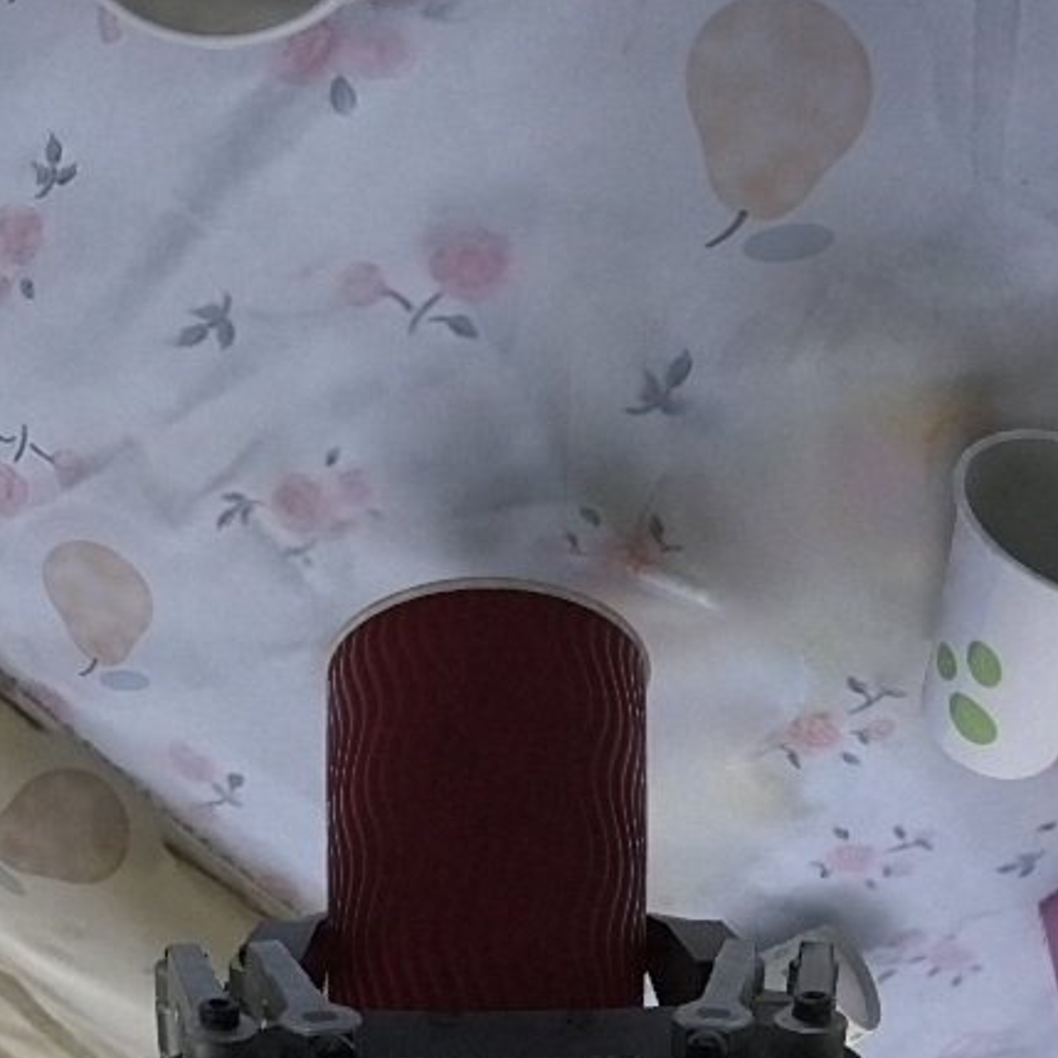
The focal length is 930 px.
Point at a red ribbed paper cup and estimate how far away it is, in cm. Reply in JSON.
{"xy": [455, 733], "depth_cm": 19.6}
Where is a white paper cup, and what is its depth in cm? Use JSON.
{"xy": [1012, 595], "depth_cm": 19.0}
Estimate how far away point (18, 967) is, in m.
0.453
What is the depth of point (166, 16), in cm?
14.0
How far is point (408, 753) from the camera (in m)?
0.198
